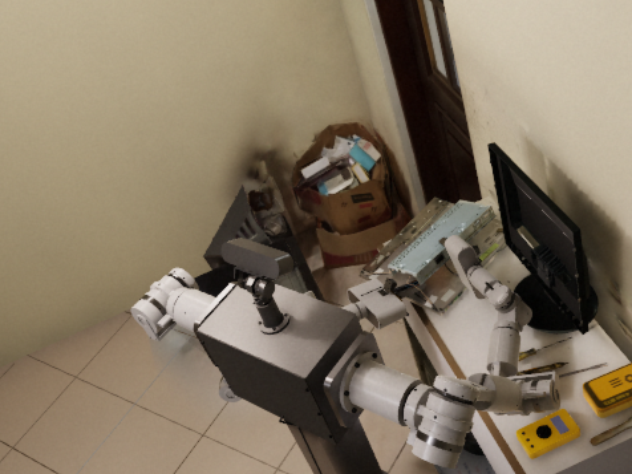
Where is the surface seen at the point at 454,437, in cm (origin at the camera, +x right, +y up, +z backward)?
(24.9, -36.1, -142.7)

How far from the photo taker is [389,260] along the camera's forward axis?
2.308 meters

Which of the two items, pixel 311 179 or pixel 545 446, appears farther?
pixel 311 179

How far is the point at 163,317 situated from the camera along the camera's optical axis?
187.7 centimetres

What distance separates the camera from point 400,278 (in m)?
2.245

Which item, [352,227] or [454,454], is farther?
[352,227]

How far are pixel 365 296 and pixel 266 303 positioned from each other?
1.848ft

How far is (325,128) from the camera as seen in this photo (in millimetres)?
3844

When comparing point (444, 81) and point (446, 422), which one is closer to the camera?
point (446, 422)

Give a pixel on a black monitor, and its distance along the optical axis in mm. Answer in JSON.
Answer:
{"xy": [553, 311], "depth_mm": 2000}

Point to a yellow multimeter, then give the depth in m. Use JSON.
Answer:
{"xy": [545, 441], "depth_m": 1.739}

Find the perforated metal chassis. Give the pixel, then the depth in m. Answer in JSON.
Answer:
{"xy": [464, 226], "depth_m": 2.204}

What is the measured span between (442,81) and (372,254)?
1049 millimetres

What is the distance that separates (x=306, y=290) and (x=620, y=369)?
5.984 feet

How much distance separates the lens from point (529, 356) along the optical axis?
1.934m

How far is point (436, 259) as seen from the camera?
7.054 ft

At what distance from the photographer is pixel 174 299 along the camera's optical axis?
186.6cm

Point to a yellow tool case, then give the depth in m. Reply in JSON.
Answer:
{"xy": [610, 400], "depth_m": 1.753}

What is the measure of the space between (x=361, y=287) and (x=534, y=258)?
1.514 ft

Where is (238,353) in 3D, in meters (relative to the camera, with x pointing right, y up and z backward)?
(-0.158, -0.238, -1.630)

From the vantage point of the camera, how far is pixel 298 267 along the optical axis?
11.113 feet
